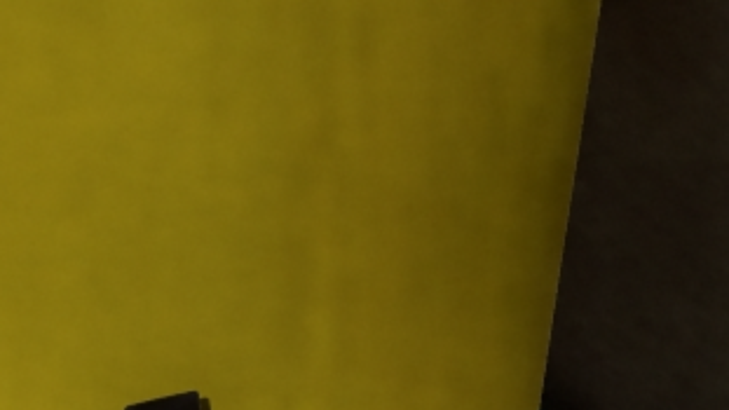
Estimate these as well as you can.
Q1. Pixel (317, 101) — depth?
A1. Estimated at 18.9 cm.

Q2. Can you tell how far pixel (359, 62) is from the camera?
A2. Approximately 18.9 cm.

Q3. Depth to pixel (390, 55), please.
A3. Depth: 19.0 cm.

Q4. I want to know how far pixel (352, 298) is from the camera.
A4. That's 19.6 cm.

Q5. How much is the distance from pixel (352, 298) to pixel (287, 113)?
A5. I get 2.0 cm.

